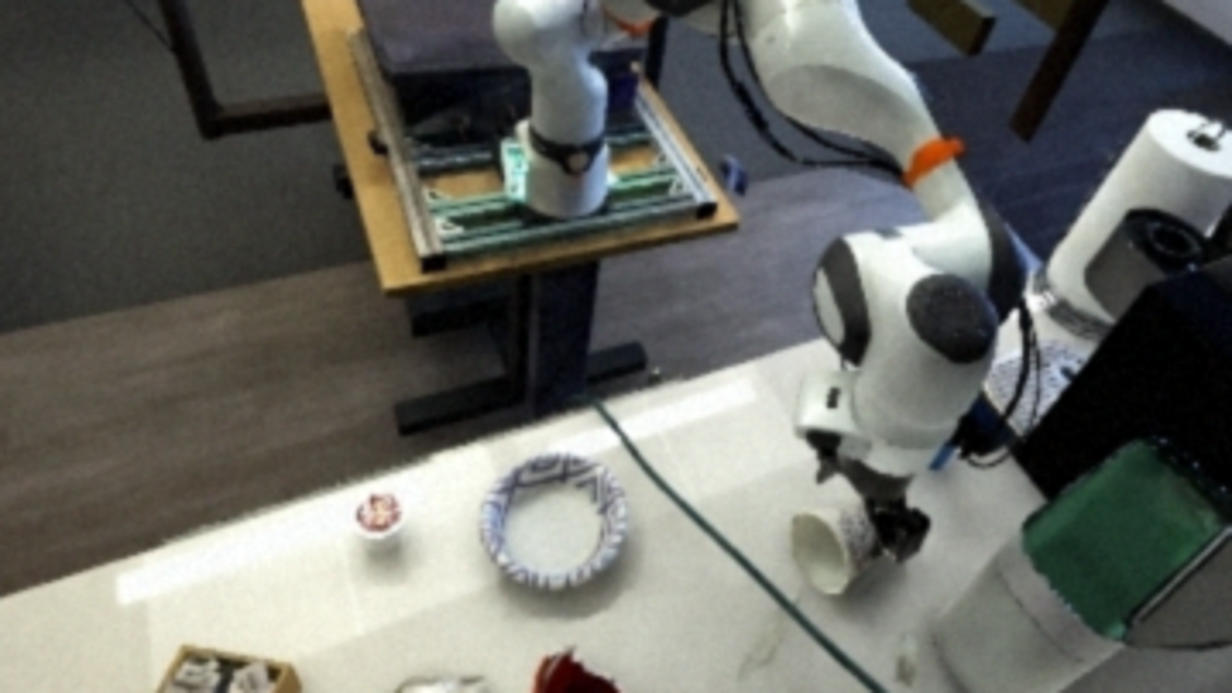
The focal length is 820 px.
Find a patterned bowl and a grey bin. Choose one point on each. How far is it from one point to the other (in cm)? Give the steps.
Patterned bowl: at (523, 533), depth ≈ 85.4 cm
Grey bin: at (1154, 574), depth ≈ 87.0 cm
Gap in the image plane ≈ 67.2 cm
Depth gap = 87.0 − 85.4 = 1.6 cm
Distance = √(gap in the image plane² + depth gap²) = √(67.2² + 1.6²) = 67.2 cm
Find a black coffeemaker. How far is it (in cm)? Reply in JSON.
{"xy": [1206, 310], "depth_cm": 81.7}
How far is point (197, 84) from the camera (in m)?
1.366
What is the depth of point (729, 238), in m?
2.546
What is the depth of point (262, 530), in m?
0.808
